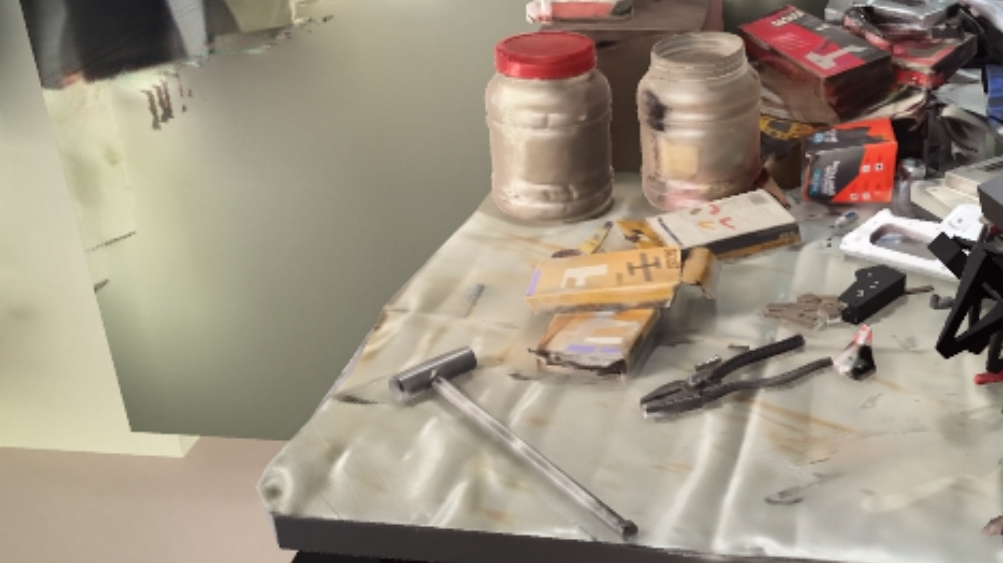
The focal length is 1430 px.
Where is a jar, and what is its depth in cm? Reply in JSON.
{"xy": [531, 138], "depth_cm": 175.2}
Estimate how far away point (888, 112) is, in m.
1.899
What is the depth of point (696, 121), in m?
1.744
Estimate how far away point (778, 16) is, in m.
1.975
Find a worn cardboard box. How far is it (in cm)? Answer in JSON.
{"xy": [606, 347], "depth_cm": 146.7}
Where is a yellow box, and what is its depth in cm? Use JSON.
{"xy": [660, 280], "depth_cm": 153.2}
